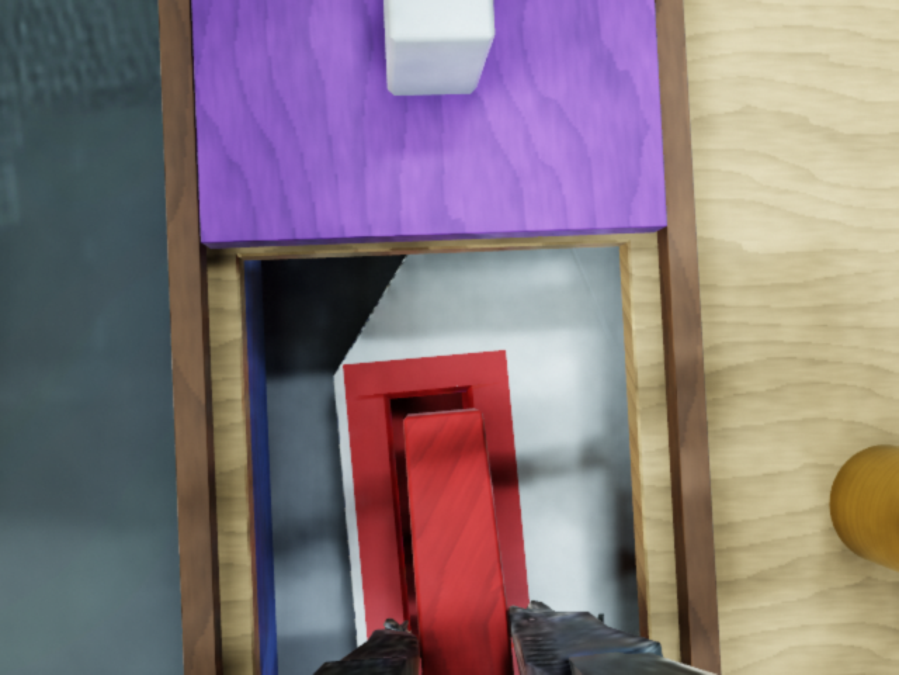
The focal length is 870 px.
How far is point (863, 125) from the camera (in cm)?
14.9
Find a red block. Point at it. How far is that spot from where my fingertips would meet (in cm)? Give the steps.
Where the fingertips would meet: pixel (462, 627), depth ≈ 14.4 cm
Red block: pixel (443, 556), depth ≈ 13.8 cm
Forward = object depth − fingertip depth = 13.8 − 14.4 = -0.6 cm
Right of the fingertips ≈ -0.3 cm
Down from the fingertips ≈ -1.3 cm
Total distance = √(forward² + right² + down²) = √((-0.6)² + (-0.3)² + (-1.3)²) = 1.5 cm
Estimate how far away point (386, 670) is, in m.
0.116
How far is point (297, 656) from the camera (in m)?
0.181
